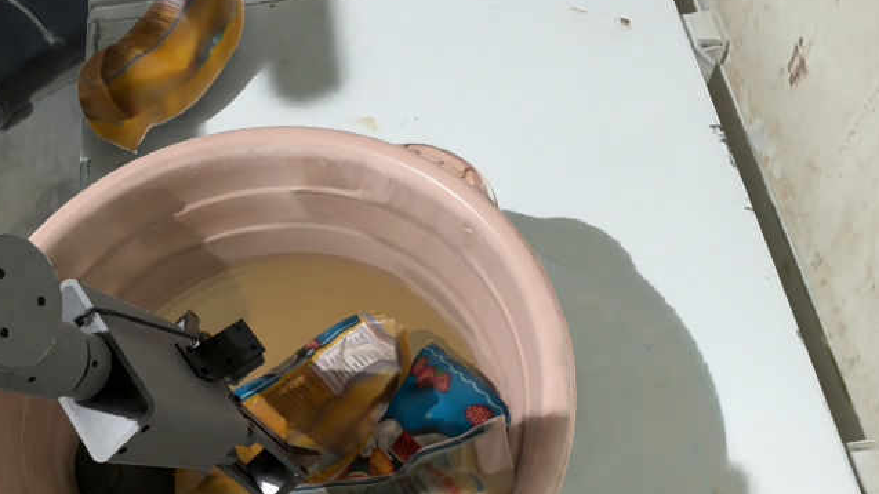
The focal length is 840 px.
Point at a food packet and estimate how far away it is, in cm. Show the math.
Pixel: (195, 26)
Edges: (132, 26), (199, 98)
Span in the image = √((199 - 132)² + (98 - 26)²) = 98 px
Real span ≈ 9.2 cm
Depth = focal length × real span / span in the image = 840 × 9.2 / 98 = 78.9 cm
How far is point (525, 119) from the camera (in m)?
0.839
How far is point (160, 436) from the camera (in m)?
0.427
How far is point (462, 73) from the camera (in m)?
0.869
